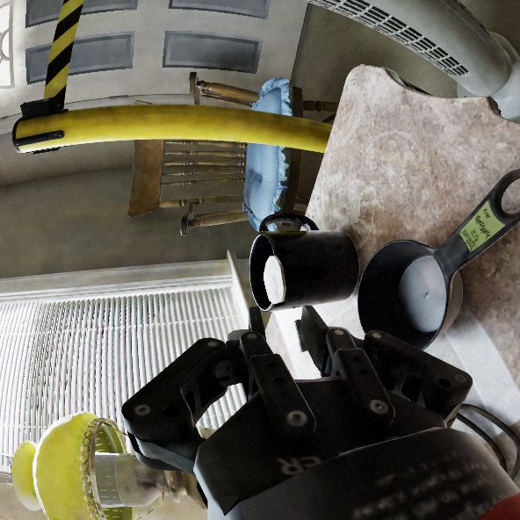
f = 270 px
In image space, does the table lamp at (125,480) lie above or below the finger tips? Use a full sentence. The table lamp at (125,480) appears below the finger tips in the picture.
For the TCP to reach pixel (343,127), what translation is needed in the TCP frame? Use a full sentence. The hand-frame displacement from the fingertips to pixel (343,127) is 3.8 inches right, 6.3 inches up and 5.4 inches forward.
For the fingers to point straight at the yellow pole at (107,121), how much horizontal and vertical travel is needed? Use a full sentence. Aiming the tool tip at the yellow pole at (107,121) without moving forward requires 8.9 inches left and 8.4 inches up.
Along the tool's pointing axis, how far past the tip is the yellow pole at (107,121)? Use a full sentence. Looking down the gripper's axis, the fingertips are behind the yellow pole at (107,121) by 10.3 inches.
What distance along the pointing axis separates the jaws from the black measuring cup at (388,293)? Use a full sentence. The remaining forward travel before the fingers are even with the black measuring cup at (388,293) is 1.6 inches.
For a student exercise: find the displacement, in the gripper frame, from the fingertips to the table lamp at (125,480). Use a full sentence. In the end effector's own frame, reaching the table lamp at (125,480) takes a move of 6.7 inches left, 9.3 inches down and 0.9 inches forward.
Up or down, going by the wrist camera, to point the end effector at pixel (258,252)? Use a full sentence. Going by the hand-eye camera, the hand must shift toward pixel (258,252) up.
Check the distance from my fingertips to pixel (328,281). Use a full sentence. The separation between the fingertips and pixel (328,281) measures 4.2 inches.
